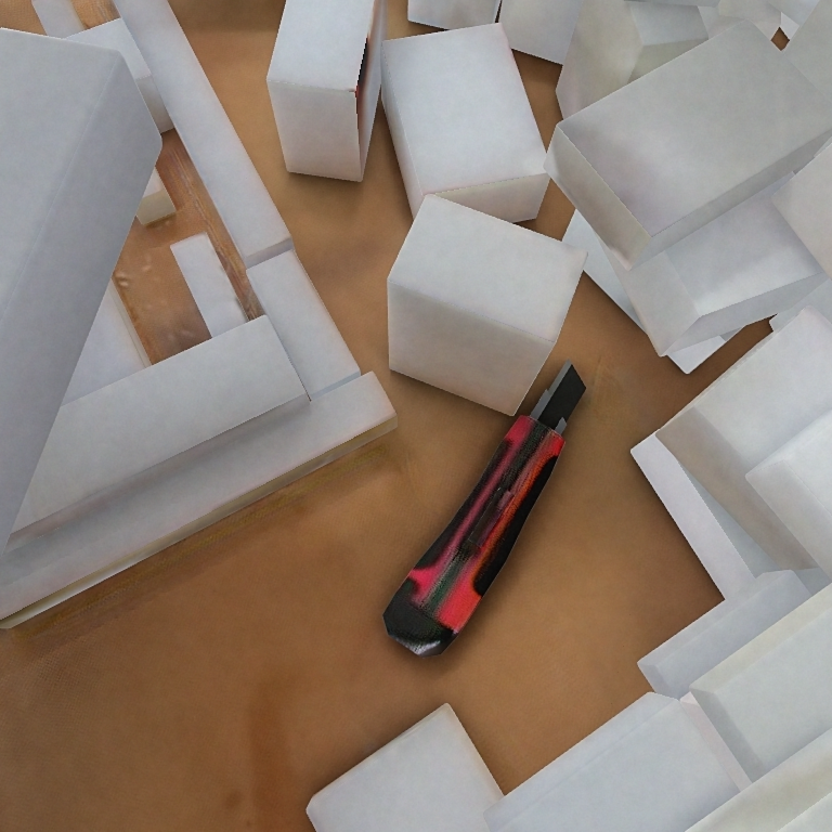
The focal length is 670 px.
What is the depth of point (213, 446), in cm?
36.1
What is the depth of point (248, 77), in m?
0.470
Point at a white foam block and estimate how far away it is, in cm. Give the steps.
Position in the image: (471, 346)
Edges: (390, 273), (557, 336)
Size in the image = √((557 - 390)² + (336 - 273)²) = 178 px
Real size ≈ 8.0 cm
Depth = focal length · real size / size in the image = 670 · 8.0 / 178 = 30.1 cm
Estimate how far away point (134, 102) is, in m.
0.262
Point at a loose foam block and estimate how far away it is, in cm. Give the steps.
Position in the image: (726, 107)
Edges: (576, 208), (799, 70)
Size in the image = √((799 - 576)² + (208 - 70)²) = 262 px
Real size ≈ 12.1 cm
Depth = focal length · real size / size in the image = 670 · 12.1 / 262 = 30.9 cm
